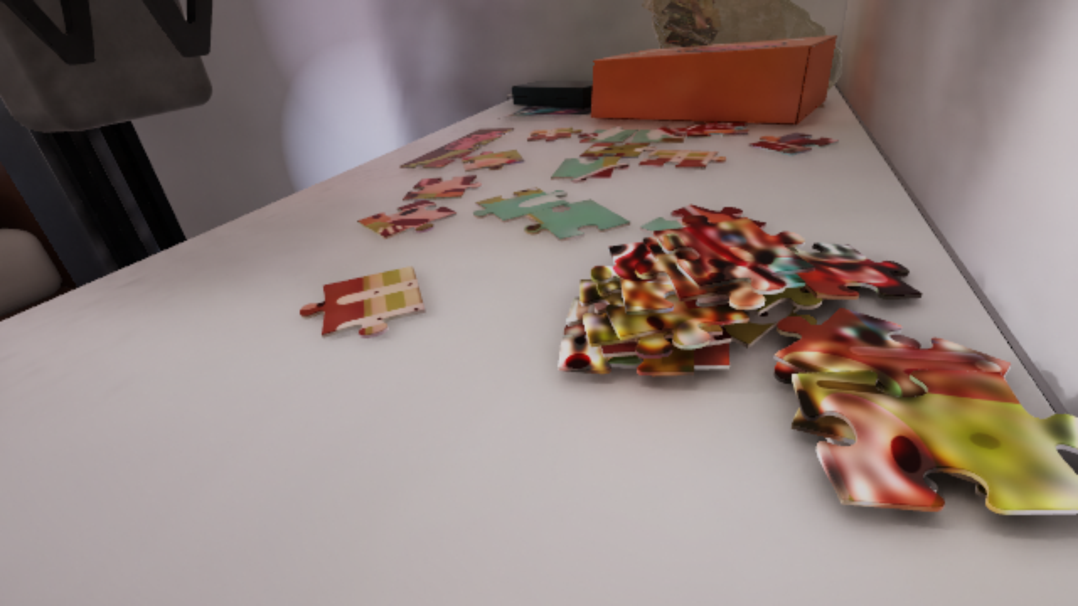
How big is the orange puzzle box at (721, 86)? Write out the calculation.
Real size ≈ 23.8 cm
Edges: (591, 96), (828, 78)
Size in pixels = √((828 - 591)² + (96 - 78)²) = 238 px
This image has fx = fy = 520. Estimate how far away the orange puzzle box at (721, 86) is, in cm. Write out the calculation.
Distance = focal length · real size / size in pixels = 520 · 23.8 / 238 = 52.0 cm
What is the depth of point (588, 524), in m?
0.131
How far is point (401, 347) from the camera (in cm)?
21.2
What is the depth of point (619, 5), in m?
0.713
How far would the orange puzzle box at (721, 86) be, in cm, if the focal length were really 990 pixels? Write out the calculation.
Distance = focal length · real size / size in pixels = 990 · 23.8 / 238 = 99.0 cm
